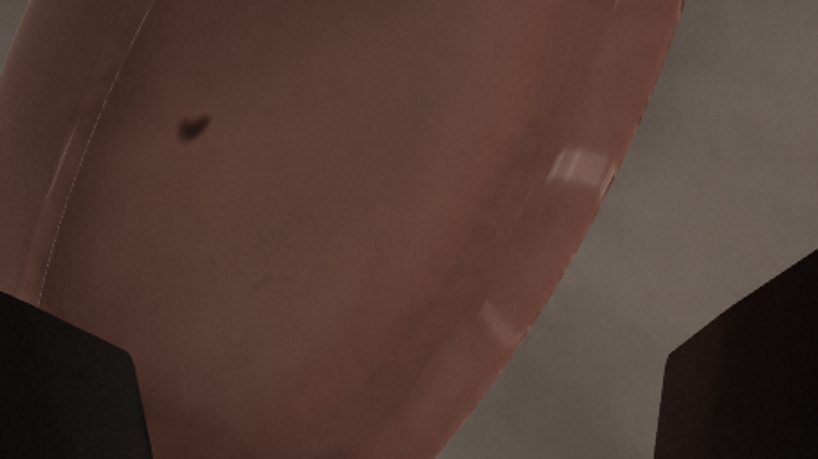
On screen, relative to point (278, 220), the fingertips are lower.
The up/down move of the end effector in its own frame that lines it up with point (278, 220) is 1.3in down.
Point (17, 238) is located 1.9in from the end effector's fingertips.
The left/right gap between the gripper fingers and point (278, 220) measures 1.1in left.
